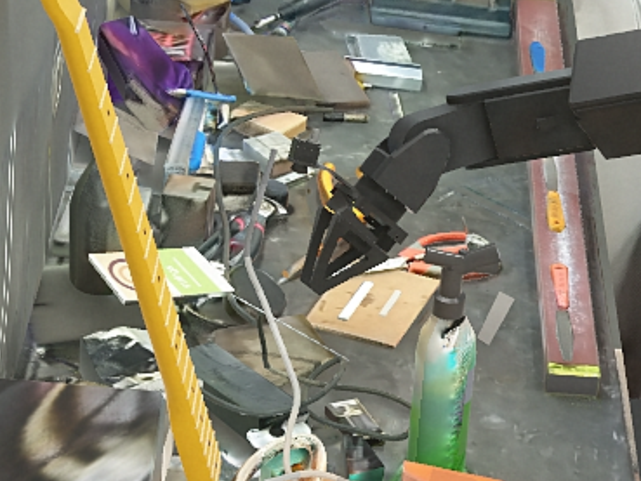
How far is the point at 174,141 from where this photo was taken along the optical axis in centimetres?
291.3

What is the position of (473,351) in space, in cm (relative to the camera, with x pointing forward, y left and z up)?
(237.6, -13.9, -10.1)

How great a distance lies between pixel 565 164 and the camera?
9.718 feet

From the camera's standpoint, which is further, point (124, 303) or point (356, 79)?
point (356, 79)

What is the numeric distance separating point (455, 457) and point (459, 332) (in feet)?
0.438

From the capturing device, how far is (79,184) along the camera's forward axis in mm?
2656

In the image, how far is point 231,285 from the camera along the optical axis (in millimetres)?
2654

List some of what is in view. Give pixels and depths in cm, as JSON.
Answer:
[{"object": "long red beam", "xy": [567, 249], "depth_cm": 279.0}, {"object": "green spray bottle", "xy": [449, 381], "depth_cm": 237.4}, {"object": "dark bench vice", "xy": [490, 14], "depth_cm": 331.6}]

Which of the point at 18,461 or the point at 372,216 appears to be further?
the point at 372,216

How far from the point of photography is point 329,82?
10.247 ft

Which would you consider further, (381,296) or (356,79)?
(356,79)

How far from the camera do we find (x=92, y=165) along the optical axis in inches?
104.16

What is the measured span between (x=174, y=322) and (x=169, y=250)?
35.0 centimetres

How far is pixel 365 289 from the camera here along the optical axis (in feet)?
8.948

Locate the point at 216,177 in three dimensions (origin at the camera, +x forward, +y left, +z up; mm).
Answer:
(2857, 113, 68)

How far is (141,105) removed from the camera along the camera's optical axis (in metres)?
2.930

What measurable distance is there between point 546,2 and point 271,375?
96.3 centimetres

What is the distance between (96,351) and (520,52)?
90.9 cm
